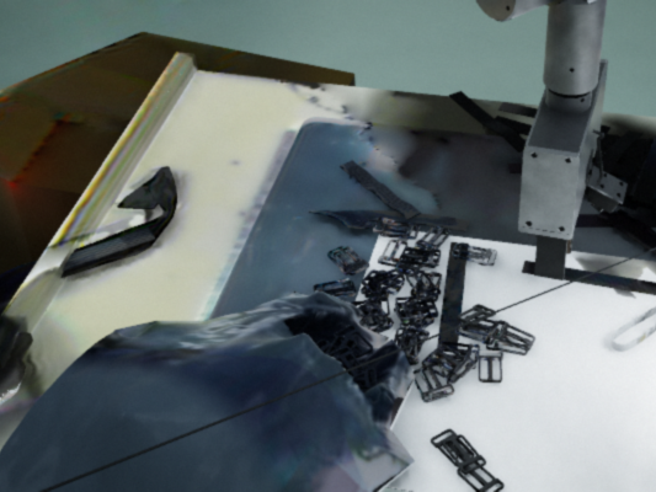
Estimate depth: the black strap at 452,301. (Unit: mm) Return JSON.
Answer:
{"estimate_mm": 1051}
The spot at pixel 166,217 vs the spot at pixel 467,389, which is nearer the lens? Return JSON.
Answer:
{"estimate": "spot at pixel 467,389"}
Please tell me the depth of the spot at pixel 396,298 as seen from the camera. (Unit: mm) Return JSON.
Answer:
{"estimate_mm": 1047}
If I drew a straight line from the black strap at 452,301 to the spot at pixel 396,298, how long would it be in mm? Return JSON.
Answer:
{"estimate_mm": 50}
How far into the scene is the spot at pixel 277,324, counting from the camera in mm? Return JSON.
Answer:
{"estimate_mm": 973}
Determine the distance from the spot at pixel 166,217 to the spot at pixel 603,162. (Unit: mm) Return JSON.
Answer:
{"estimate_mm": 439}
